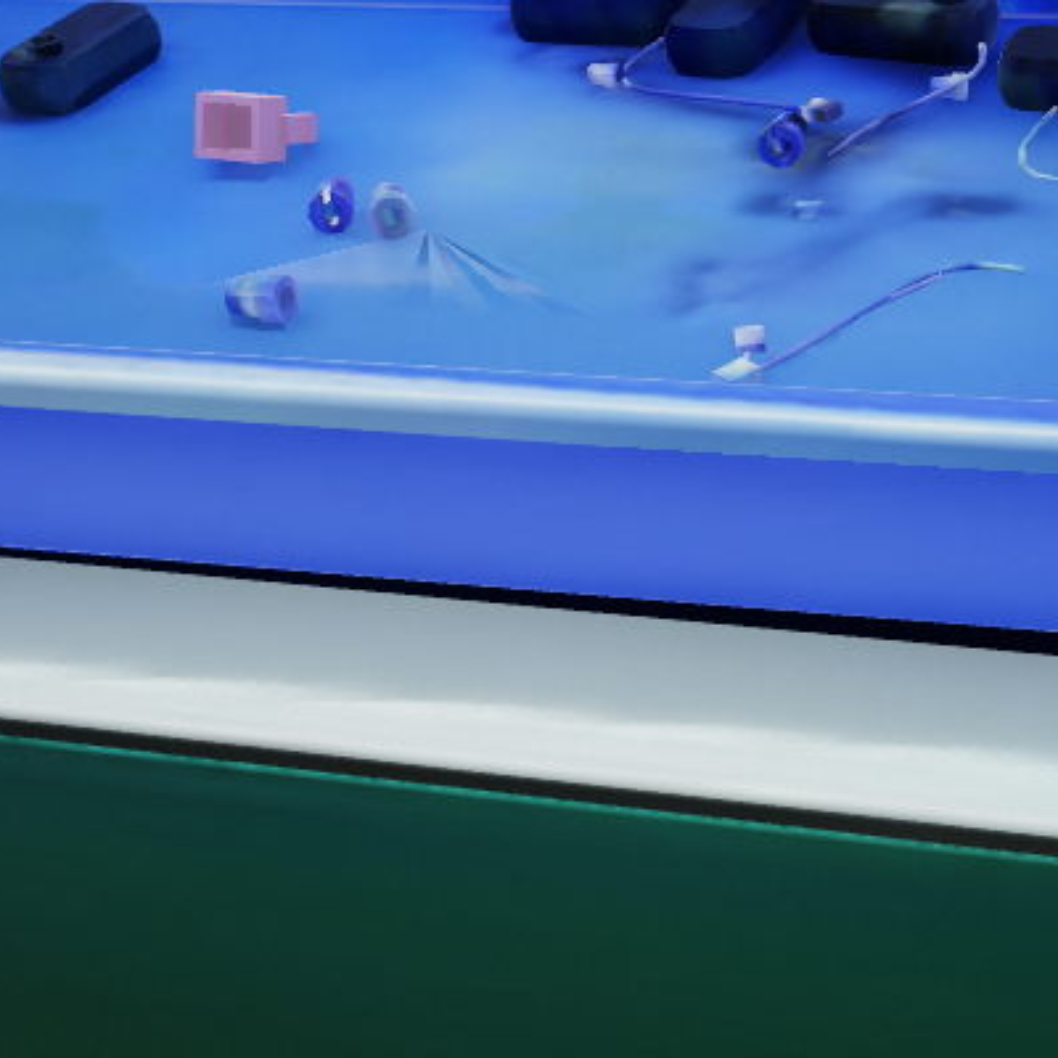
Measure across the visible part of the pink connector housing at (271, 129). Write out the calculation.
Physical size ≈ 2.8 cm
Edge pixels: (195, 123), (317, 133)
Apparent size = √((317 − 195)² + (133 − 123)²) = 122 px
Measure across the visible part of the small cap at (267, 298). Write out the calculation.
Physical size ≈ 1.5 cm
Edge pixels: (224, 298), (298, 298)
Apparent size = 298 − 224 = 74 px
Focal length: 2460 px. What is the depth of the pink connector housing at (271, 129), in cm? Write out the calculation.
Depth = focal length × physical size ÷ apparent size = 2460 × 2.8 ÷ 122 = 56.5 cm
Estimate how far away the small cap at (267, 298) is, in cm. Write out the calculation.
Depth = focal length × physical size ÷ apparent size = 2460 × 1.5 ÷ 74 = 49.9 cm
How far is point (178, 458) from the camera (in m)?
0.40
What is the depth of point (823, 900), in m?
0.35
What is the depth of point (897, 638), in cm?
39.7
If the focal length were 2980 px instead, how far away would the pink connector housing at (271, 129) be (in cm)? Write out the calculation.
Depth = focal length × physical size ÷ apparent size = 2980 × 2.8 ÷ 122 = 68.4 cm
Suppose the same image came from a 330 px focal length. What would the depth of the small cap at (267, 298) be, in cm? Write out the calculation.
Depth = focal length × physical size ÷ apparent size = 330 × 1.5 ÷ 74 = 6.7 cm
